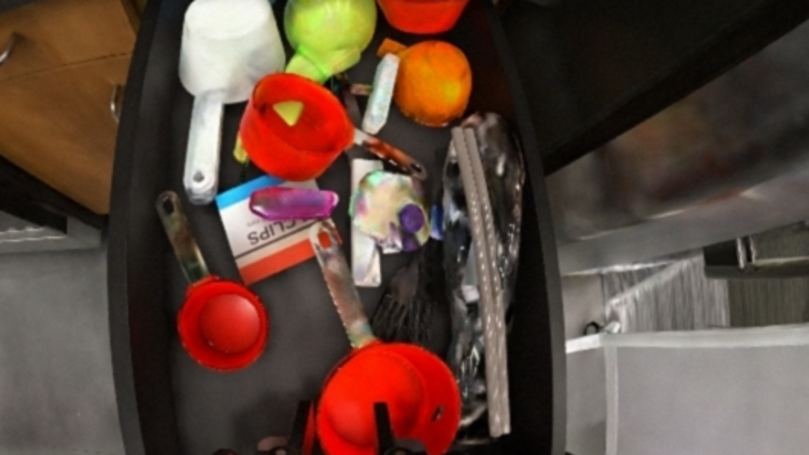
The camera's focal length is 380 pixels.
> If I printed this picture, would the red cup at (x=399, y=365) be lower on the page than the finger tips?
No.
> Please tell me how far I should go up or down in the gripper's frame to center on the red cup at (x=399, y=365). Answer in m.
0.019 meters down.
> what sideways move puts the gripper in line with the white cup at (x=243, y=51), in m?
0.070 meters left.
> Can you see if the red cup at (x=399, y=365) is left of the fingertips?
No.
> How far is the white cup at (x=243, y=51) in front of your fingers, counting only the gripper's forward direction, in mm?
Approx. 90 millimeters.
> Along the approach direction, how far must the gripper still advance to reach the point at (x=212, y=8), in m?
Approx. 0.085 meters.
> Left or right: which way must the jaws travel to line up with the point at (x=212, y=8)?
Left.
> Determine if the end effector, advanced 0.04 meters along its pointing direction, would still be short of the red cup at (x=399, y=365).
Yes.
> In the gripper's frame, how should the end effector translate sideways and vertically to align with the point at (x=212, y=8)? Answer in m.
0.094 meters left, 0.240 meters up.
